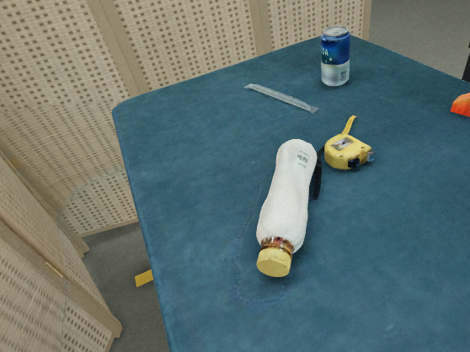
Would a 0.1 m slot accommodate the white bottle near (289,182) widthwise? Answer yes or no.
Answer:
yes
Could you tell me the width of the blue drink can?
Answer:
about 0.061 m
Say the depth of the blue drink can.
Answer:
about 0.655 m
